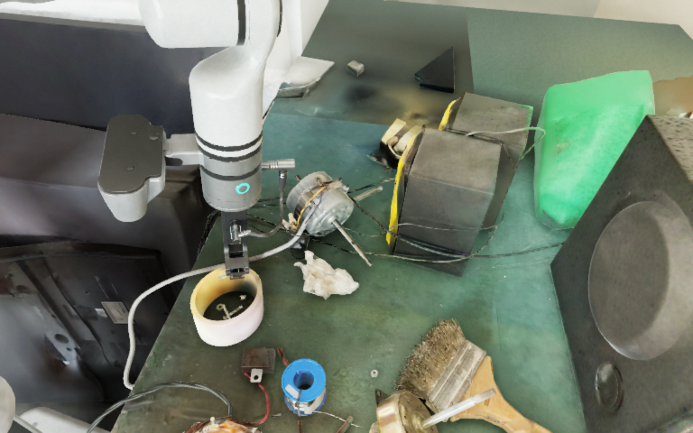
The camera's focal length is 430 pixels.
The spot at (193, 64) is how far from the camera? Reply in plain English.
That's 0.878 m.
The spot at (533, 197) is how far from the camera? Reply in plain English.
That's 0.746 m.
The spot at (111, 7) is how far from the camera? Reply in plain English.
That's 0.894 m.
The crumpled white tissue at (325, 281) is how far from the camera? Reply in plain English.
That's 0.573 m.
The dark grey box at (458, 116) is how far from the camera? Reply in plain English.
That's 0.611 m.
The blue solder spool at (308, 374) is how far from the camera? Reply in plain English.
That's 0.488 m.
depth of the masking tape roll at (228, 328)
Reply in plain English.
About 0.516 m.
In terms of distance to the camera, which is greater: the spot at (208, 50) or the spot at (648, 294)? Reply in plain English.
The spot at (208, 50) lies farther out.
